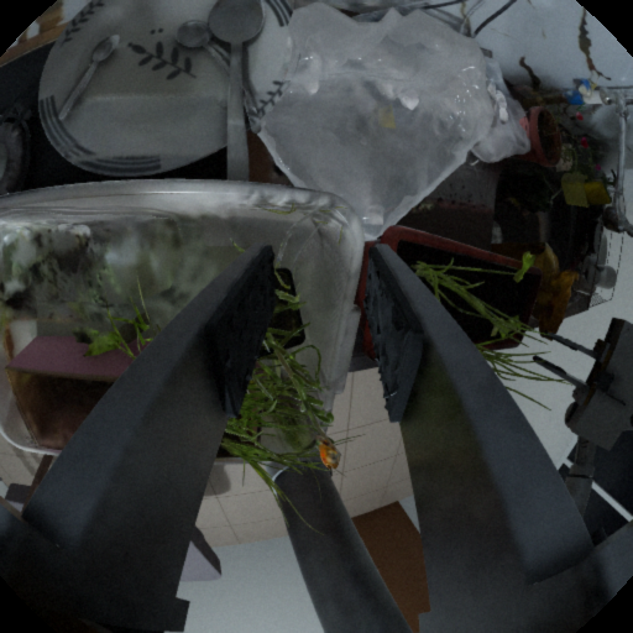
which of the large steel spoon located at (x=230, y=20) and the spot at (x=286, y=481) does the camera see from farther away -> Between the large steel spoon located at (x=230, y=20) and the spot at (x=286, y=481), the object deeper in the scene is the spot at (x=286, y=481).
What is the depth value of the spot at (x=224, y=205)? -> The camera sees the spot at (x=224, y=205) at a depth of 0.200m.
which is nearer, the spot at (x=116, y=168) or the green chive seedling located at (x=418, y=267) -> Between the green chive seedling located at (x=418, y=267) and the spot at (x=116, y=168), the nearer to the camera turns out to be the spot at (x=116, y=168).
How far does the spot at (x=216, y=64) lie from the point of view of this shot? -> The distance between the lens and the spot at (x=216, y=64) is 0.178m.
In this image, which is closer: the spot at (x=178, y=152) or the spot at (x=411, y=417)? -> For the spot at (x=178, y=152) versus the spot at (x=411, y=417), closer to the camera is the spot at (x=411, y=417).
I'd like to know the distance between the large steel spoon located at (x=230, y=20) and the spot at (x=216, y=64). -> Measured in 3D, the distance from the large steel spoon located at (x=230, y=20) to the spot at (x=216, y=64) is 0.055m.
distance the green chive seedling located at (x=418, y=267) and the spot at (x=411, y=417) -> The real-world distance between the green chive seedling located at (x=418, y=267) and the spot at (x=411, y=417) is approximately 0.255m.
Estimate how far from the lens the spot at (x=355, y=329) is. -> From the lens, the spot at (x=355, y=329) is about 0.249m away.
